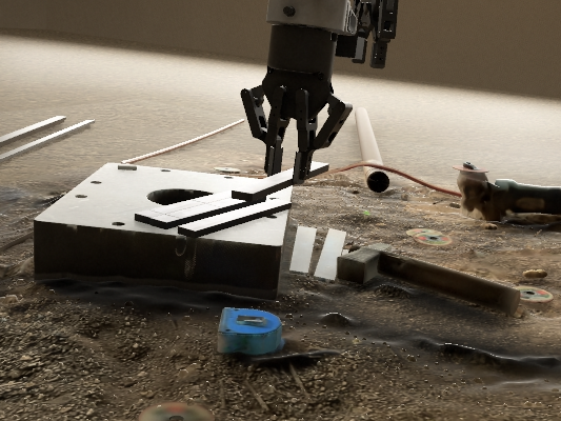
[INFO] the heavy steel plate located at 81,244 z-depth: 89.6 cm
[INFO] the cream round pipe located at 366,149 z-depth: 186.6 cm
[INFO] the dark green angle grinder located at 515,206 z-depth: 135.0 cm
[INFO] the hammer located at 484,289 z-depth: 93.0 cm
